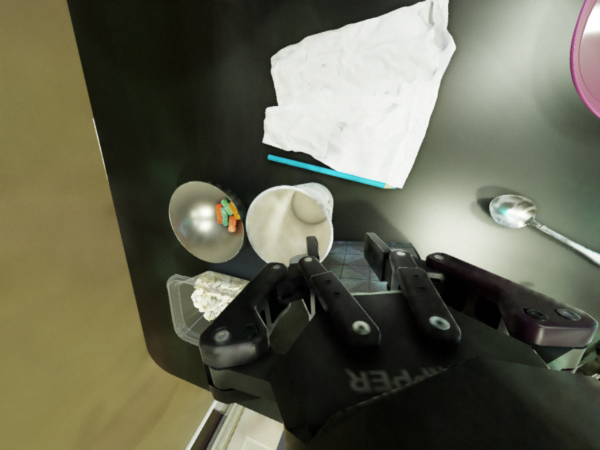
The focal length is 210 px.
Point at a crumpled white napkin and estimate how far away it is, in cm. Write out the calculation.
Location: (370, 95)
Endpoints: (285, 47), (435, 100)
Size in pixels = √((435 − 285)² + (100 − 47)²) = 159 px
True size ≈ 18.0 cm
Depth = focal length × true size ÷ size in pixels = 210 × 18.0 ÷ 159 = 23.8 cm
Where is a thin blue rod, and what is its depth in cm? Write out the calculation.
Location: (343, 176)
Endpoints: (267, 156), (395, 188)
Size in pixels = √((395 − 267)² + (188 − 156)²) = 132 px
True size ≈ 17.5 cm
Depth = focal length × true size ÷ size in pixels = 210 × 17.5 ÷ 132 = 27.8 cm
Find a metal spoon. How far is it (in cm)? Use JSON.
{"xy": [505, 205], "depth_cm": 23.5}
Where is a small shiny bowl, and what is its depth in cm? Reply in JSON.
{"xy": [187, 203], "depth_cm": 32.6}
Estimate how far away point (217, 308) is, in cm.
39.6
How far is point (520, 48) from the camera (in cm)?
19.6
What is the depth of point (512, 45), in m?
0.196
